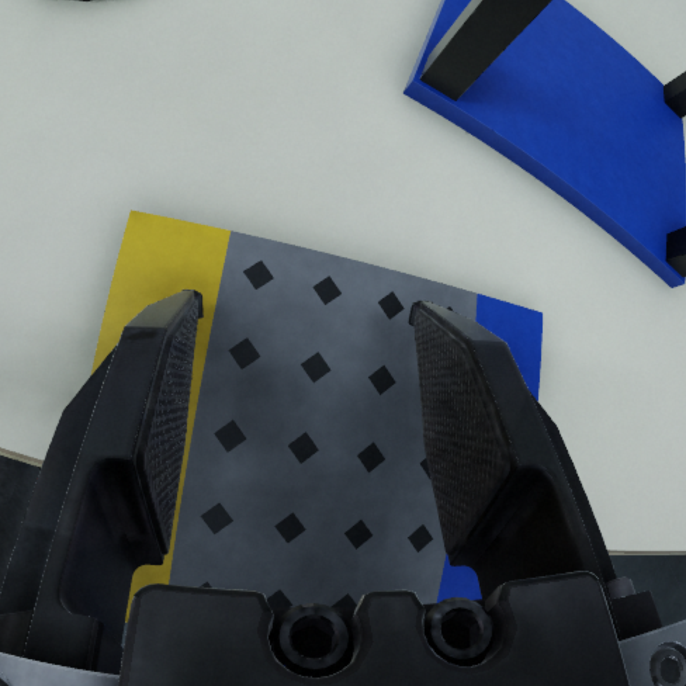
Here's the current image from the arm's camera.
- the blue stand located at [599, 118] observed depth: 178 mm
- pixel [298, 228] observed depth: 134 mm
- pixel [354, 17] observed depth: 155 mm
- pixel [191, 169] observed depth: 127 mm
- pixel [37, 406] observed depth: 105 mm
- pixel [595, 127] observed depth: 175 mm
